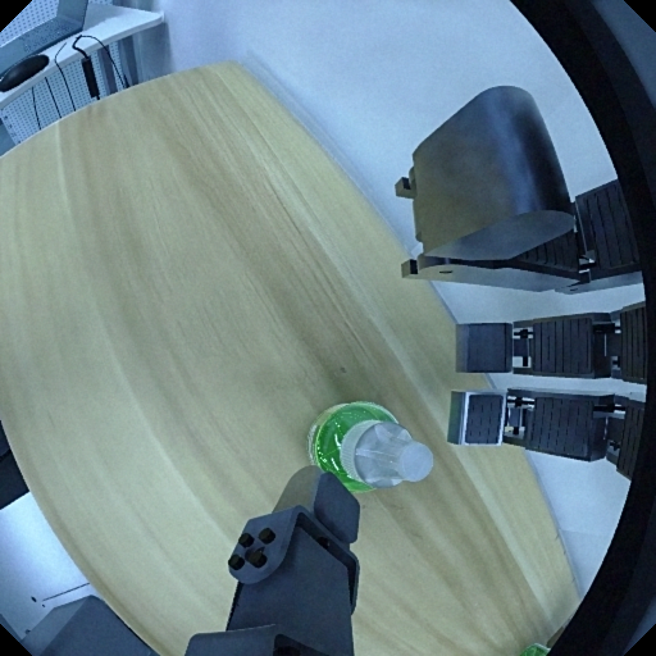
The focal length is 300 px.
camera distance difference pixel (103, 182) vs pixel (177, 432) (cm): 2.3
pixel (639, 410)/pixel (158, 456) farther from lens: pixel (158, 456)
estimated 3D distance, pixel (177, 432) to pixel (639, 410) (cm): 19.3
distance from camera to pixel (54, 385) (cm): 12.4
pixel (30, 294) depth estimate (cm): 13.0
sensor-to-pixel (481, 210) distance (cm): 3.8
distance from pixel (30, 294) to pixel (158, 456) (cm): 13.9
